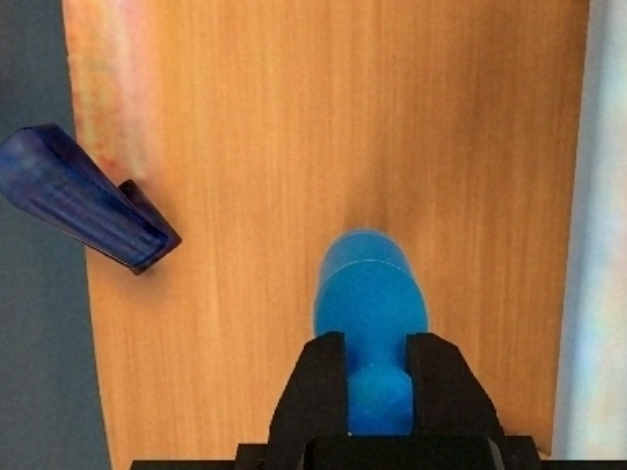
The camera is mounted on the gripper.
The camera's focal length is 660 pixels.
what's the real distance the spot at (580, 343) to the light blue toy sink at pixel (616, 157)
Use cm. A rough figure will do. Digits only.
5
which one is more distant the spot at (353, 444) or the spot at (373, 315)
spot at (373, 315)
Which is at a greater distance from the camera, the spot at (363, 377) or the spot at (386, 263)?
spot at (386, 263)
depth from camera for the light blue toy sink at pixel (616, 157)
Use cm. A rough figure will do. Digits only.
17
